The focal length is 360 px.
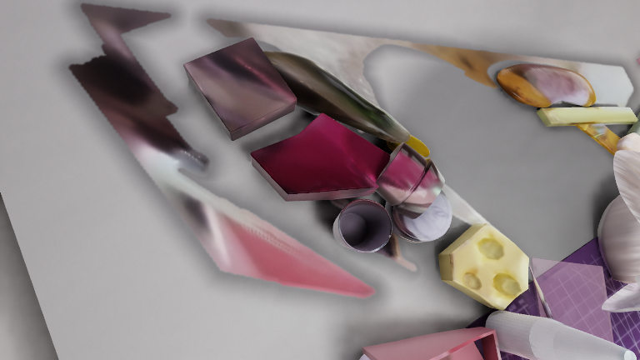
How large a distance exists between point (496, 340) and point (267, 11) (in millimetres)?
323

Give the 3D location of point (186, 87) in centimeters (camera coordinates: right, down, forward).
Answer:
(-10.8, -7.5, 28.6)

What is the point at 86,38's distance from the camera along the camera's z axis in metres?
0.28

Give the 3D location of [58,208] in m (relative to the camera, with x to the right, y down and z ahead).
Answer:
(-0.184, 0.020, 0.250)

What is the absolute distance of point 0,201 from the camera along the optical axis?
295 mm

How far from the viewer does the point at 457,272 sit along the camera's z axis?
265 mm

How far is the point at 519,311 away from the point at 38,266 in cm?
35.4

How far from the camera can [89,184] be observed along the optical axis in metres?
0.26

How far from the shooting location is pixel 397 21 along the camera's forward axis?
13.20 inches

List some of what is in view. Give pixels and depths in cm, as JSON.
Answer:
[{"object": "amber flat strip", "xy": [602, 139], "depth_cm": 33.6}, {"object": "mauve-brown square box", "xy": [235, 105], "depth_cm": 26.6}, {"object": "small cup", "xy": [353, 233], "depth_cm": 27.5}, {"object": "magenta box", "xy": [357, 161], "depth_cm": 26.3}, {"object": "yellow mold", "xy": [483, 269], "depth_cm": 27.0}]

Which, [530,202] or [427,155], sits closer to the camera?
[427,155]

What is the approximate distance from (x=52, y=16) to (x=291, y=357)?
32.1 cm

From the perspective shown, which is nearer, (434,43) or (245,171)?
(245,171)

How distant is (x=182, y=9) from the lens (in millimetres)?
303

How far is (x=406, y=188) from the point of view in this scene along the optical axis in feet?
0.82

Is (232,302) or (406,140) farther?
(406,140)

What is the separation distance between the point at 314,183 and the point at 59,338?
0.20 metres

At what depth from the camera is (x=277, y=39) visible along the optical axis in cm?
31.0
